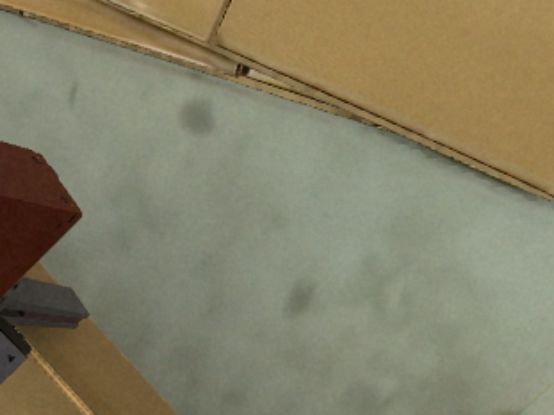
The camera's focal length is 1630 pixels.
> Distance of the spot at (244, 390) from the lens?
About 1.2 metres
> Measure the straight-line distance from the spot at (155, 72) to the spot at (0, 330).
About 0.5 metres
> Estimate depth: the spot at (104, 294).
About 1.2 metres
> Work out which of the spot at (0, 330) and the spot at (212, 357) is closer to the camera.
The spot at (0, 330)
